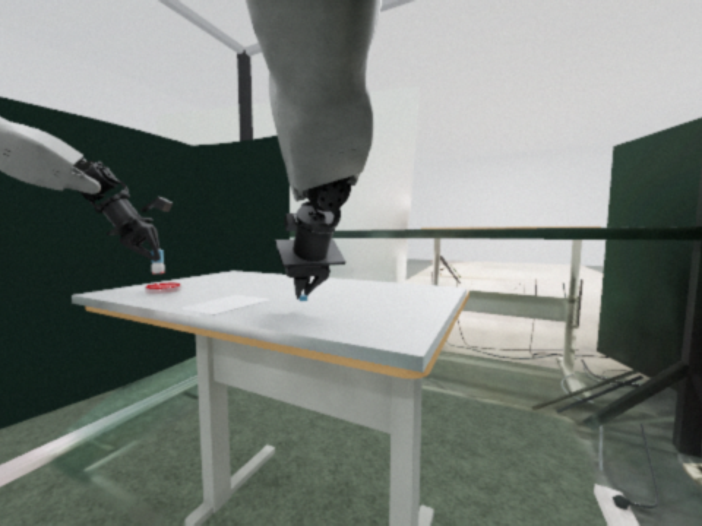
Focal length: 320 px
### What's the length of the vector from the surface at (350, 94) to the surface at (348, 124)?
Somewhere around 0.031 meters.

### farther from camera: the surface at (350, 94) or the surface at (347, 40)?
The surface at (350, 94) is the farther one.

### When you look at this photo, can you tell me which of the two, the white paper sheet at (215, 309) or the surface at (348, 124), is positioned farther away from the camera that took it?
Probably the white paper sheet at (215, 309).

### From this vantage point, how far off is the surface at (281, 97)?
Somewhere near 0.284 meters.

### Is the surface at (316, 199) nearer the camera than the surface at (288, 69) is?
No

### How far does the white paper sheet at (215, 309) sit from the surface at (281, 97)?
It's about 0.421 meters.

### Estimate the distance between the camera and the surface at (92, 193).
Somewhere near 0.666 meters.

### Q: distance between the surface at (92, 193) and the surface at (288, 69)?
Around 0.669 meters.

